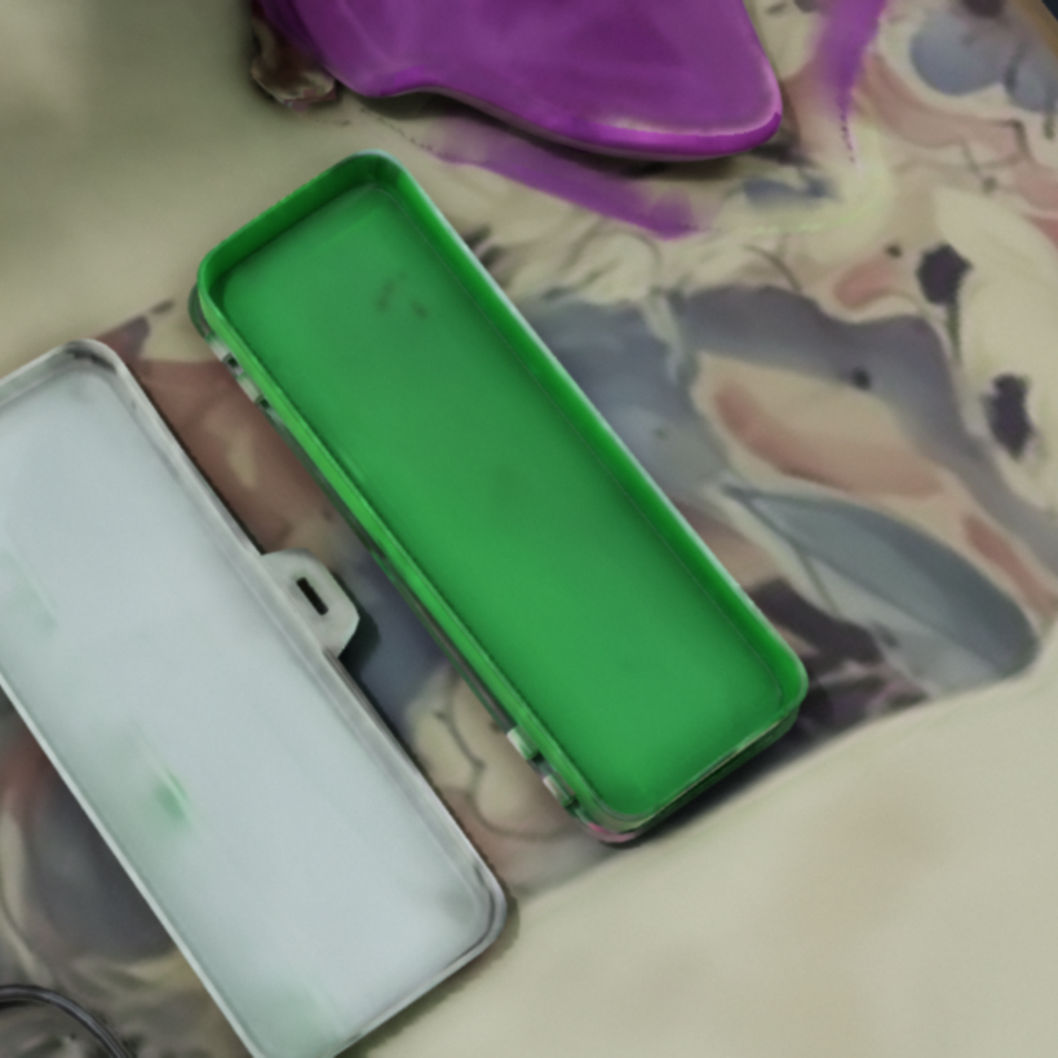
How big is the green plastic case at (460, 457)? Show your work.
Actual span ≈ 20.7 cm
Edges: (264, 212), (719, 780)
Apparent span = √((719 - 264)² + (780 - 212)²) = 728 px
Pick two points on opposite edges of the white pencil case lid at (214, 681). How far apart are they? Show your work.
Actual span ≈ 9.1 cm
Edges: (66, 783), (344, 593)
Apparent span = √((344 - 66)² + (783 - 593)²) = 337 px
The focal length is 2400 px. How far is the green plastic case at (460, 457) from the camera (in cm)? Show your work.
Distance = focal length · actual span / apparent span = 2400 · 20.7 / 728 = 68.2 cm
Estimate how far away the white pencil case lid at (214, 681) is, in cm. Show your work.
Distance = focal length · actual span / apparent span = 2400 · 9.1 / 337 = 64.8 cm
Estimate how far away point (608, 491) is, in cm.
67.3
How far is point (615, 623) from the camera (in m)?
0.661
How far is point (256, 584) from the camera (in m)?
0.663
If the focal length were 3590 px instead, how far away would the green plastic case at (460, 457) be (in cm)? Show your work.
Distance = focal length · actual span / apparent span = 3590 · 20.7 / 728 = 102.1 cm
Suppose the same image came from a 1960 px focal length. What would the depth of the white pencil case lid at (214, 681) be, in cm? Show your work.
Distance = focal length · actual span / apparent span = 1960 · 9.1 / 337 = 52.9 cm
